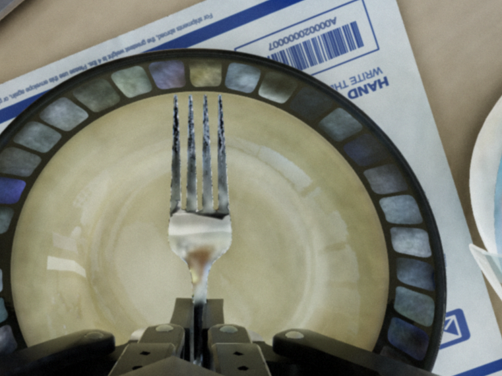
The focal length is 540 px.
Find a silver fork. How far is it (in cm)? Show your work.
Position in the image: (208, 234)
Edge pixels: (168, 230), (231, 230)
Size in the image = 231 - 168 = 63 px
Actual size ≈ 2.3 cm
Distance = focal length · actual size / size in the image = 540 · 2.3 / 63 = 19.7 cm
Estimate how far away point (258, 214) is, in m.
0.26
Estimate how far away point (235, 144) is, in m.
0.25
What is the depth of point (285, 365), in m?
0.14
